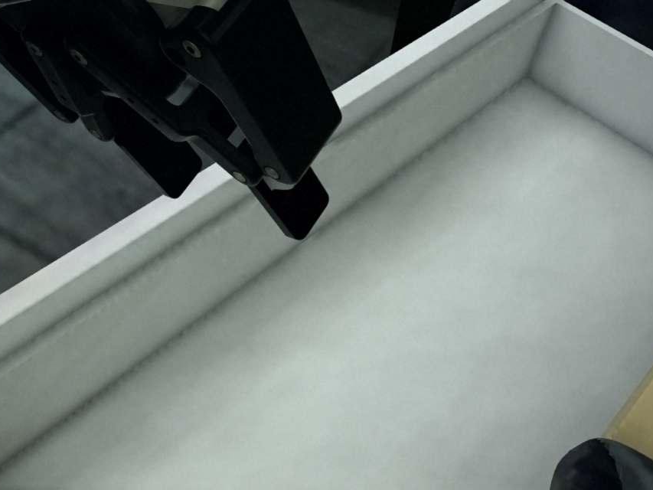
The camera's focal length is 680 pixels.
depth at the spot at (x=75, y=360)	0.43 metres
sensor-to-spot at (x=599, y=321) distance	0.56 metres
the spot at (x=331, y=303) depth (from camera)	0.54 metres
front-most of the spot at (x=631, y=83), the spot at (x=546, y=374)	the spot at (x=546, y=374)
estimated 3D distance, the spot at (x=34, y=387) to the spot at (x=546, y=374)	0.36 metres
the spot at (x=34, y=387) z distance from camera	0.42 metres
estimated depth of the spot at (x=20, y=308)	0.38 metres
